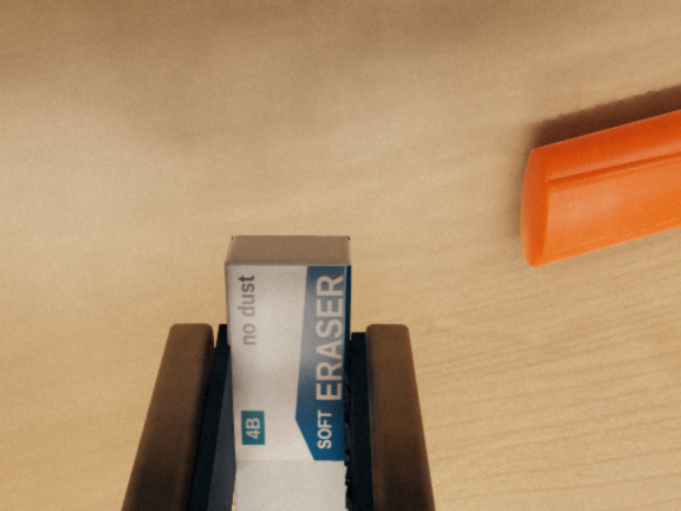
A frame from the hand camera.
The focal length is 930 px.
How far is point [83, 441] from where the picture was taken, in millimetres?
~215 mm
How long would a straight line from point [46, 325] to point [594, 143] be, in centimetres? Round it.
~12 cm
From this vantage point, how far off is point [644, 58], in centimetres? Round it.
~19 cm
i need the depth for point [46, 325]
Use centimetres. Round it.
~20 cm
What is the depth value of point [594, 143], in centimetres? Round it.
~18 cm
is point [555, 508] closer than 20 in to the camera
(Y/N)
Y
